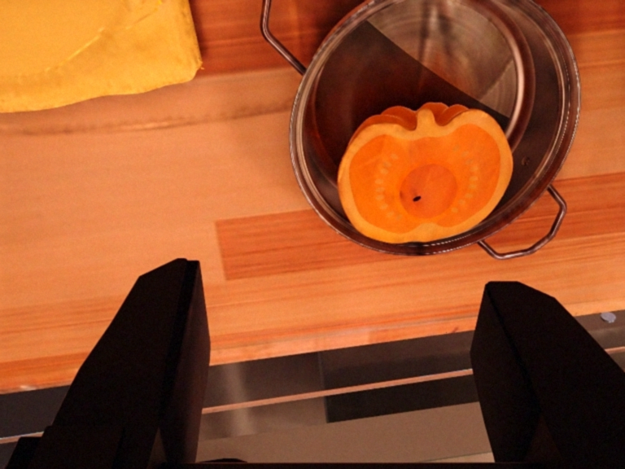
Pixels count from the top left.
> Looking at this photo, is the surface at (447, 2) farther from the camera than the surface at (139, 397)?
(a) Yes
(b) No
(a)
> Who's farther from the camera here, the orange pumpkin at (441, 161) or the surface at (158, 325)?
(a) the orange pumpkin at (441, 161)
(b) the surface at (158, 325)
(a)
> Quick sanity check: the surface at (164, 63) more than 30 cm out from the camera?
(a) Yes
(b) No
(b)
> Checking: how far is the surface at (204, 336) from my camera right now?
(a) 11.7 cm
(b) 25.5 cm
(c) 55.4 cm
(a)
